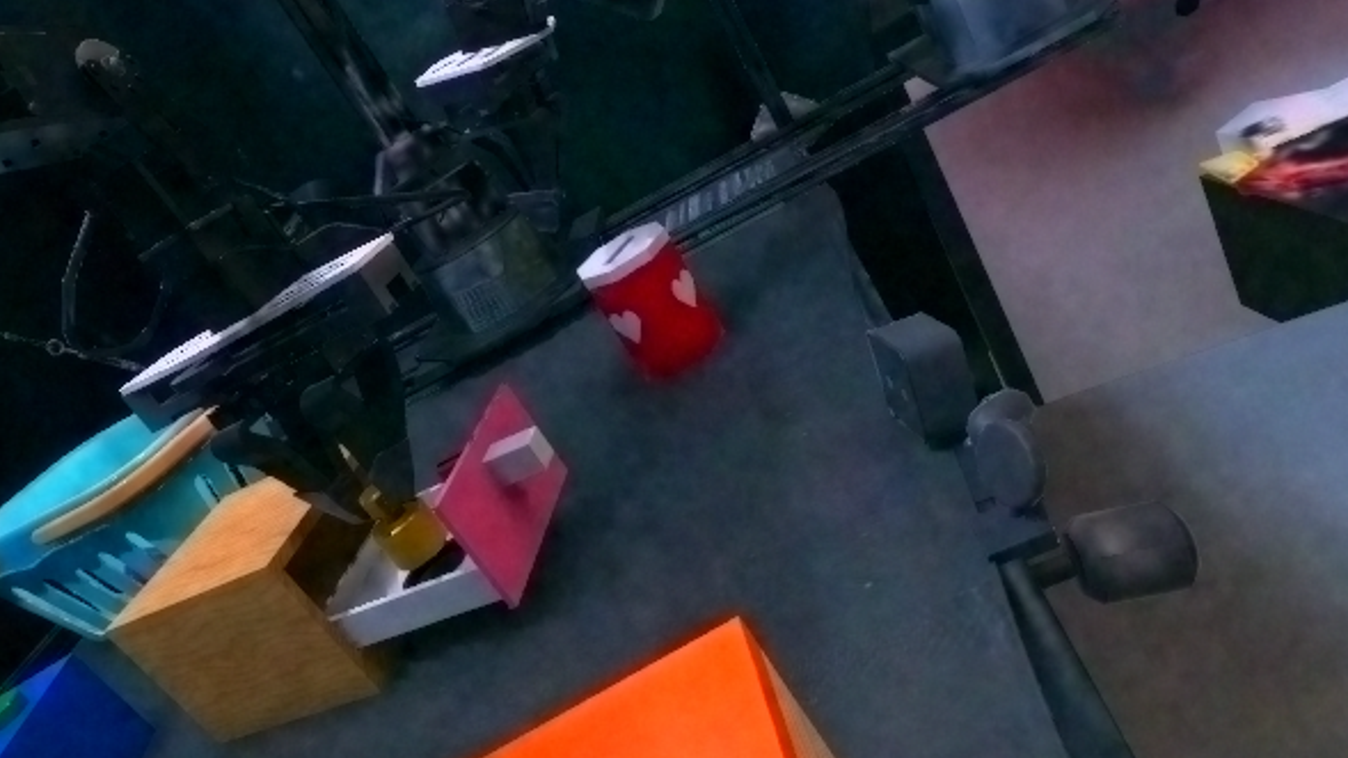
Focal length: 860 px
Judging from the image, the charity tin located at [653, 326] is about 0.102 metres long.
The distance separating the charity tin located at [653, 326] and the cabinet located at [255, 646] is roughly 0.287 metres.
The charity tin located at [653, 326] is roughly 0.063 metres across.
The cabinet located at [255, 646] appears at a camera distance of 0.439 metres.
